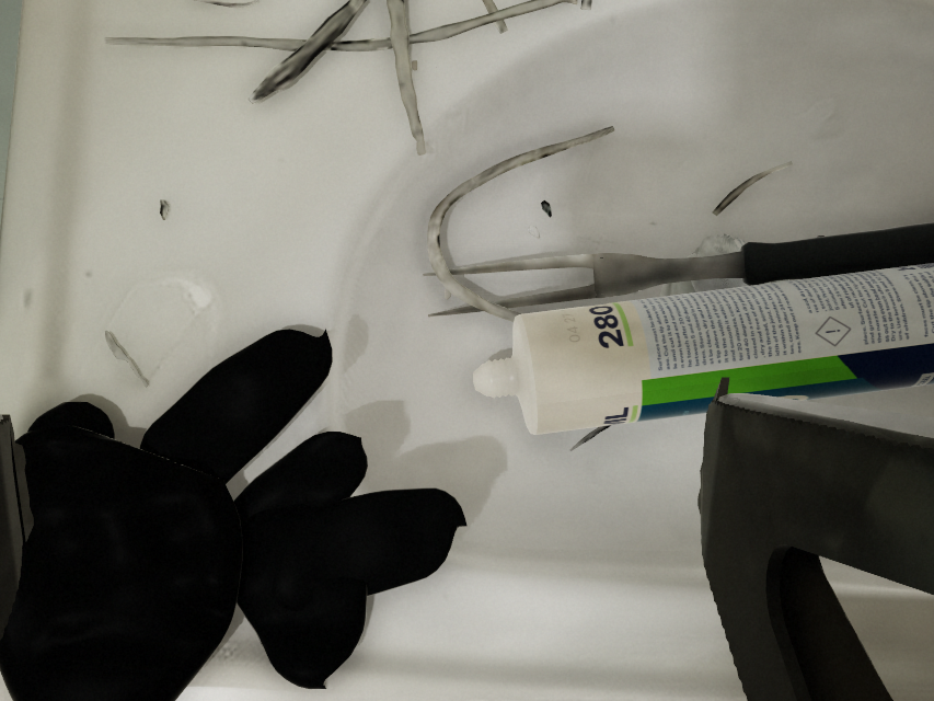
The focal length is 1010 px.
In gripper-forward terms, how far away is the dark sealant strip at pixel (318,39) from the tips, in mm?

287 millimeters

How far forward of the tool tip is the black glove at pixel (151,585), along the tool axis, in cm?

18.2 centimeters

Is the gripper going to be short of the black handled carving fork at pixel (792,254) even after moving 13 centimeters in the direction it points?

Yes

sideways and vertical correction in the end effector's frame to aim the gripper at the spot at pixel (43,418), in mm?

116 millimeters to the left / 95 millimeters down

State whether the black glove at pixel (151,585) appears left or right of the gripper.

Left

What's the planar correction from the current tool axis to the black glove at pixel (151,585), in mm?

78 millimeters to the left / 139 millimeters down

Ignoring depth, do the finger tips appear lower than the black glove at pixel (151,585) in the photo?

No

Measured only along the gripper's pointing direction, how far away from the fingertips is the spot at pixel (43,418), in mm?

211 millimeters

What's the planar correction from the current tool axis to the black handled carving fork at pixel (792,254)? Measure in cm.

15.6 centimeters to the right / 6.7 centimeters down

